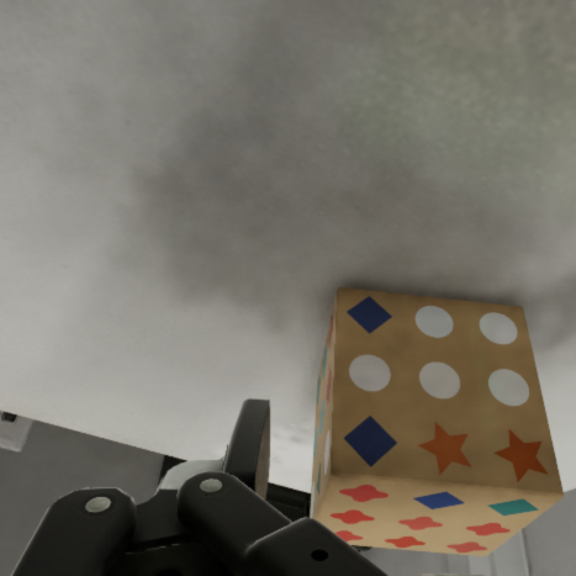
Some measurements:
How wide is the cube from the gripper's point of view in mm?
Answer:
67 millimetres.
How far back from the lens is the cube in mm?
Answer:
143 millimetres.
